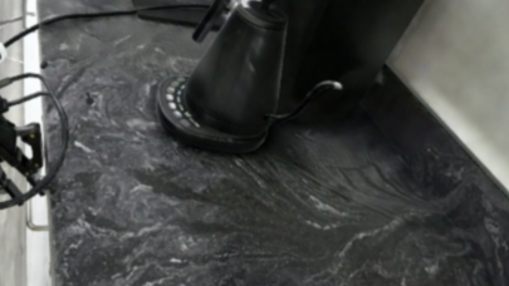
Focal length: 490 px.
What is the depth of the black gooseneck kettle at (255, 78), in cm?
69.3
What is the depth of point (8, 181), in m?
0.69
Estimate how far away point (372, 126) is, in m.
0.95
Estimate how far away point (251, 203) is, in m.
0.67
